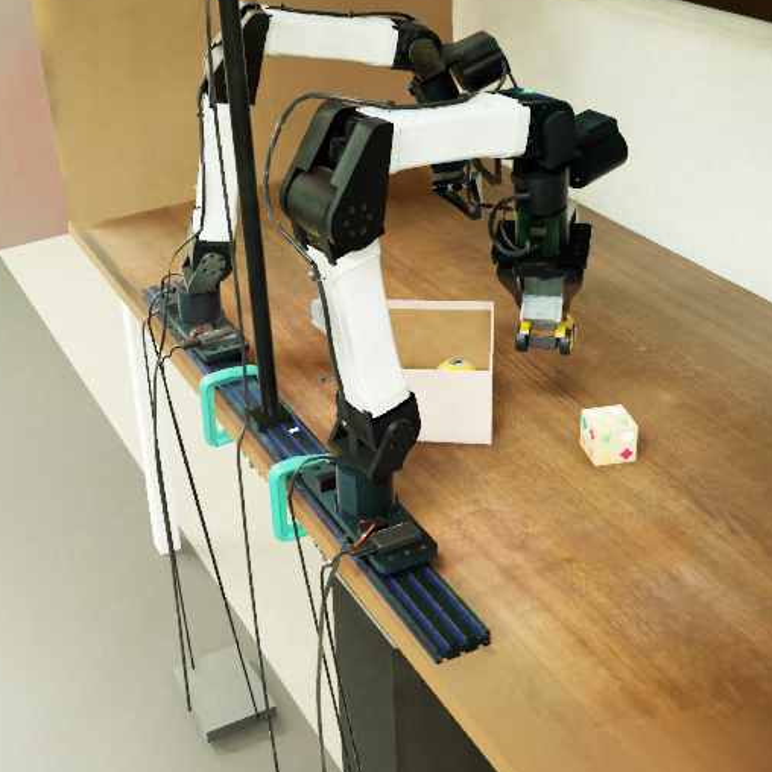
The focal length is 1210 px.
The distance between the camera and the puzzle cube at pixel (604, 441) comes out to 1.41m.
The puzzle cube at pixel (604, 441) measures 0.07m across.
